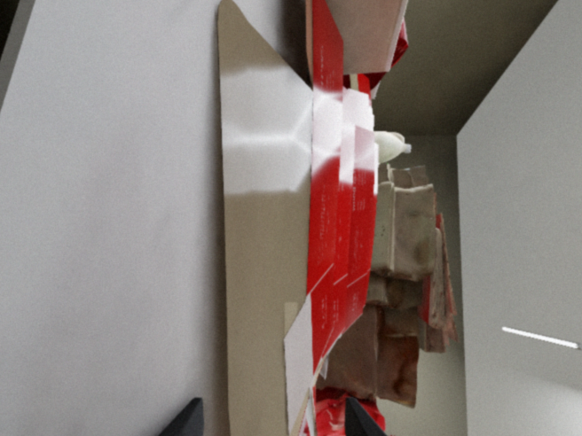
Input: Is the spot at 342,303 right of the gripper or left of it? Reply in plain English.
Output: The spot at 342,303? right.
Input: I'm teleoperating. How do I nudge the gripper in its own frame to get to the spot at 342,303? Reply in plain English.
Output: Using the gripper's own axes, the move from the fingertips to the spot at 342,303 is 85 millimetres to the right, 82 millimetres down and 217 millimetres forward.
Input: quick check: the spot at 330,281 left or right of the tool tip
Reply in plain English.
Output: I'm going with right.
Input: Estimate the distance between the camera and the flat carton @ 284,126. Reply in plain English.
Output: About 133 millimetres.
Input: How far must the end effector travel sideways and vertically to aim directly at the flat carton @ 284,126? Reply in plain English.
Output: Translate 5 millimetres to the right and 113 millimetres up.
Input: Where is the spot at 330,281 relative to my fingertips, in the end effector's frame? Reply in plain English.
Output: The TCP reaches the spot at 330,281 after a tool-frame translation of 58 millimetres to the right, 29 millimetres down and 169 millimetres forward.
